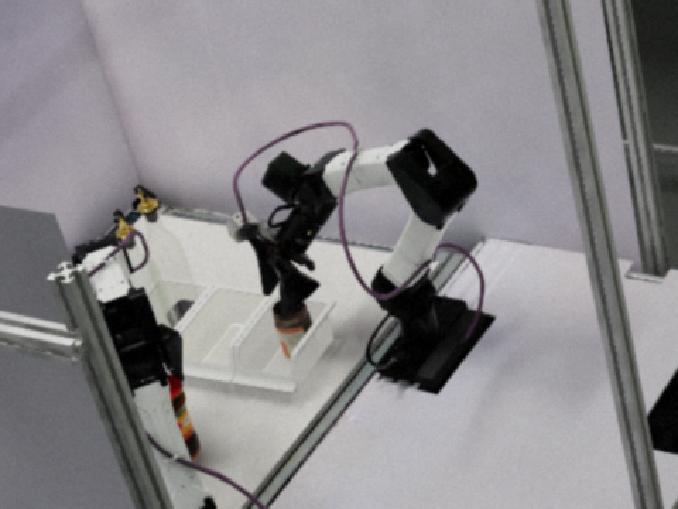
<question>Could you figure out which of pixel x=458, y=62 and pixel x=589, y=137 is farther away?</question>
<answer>Pixel x=458, y=62.</answer>
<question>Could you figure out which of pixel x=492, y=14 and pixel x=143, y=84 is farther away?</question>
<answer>Pixel x=143, y=84.</answer>
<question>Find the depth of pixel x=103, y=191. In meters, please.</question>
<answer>3.96 metres.</answer>
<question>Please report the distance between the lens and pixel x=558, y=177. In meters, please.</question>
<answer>3.48 metres.</answer>
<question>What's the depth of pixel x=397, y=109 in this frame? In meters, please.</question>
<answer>3.58 metres.</answer>
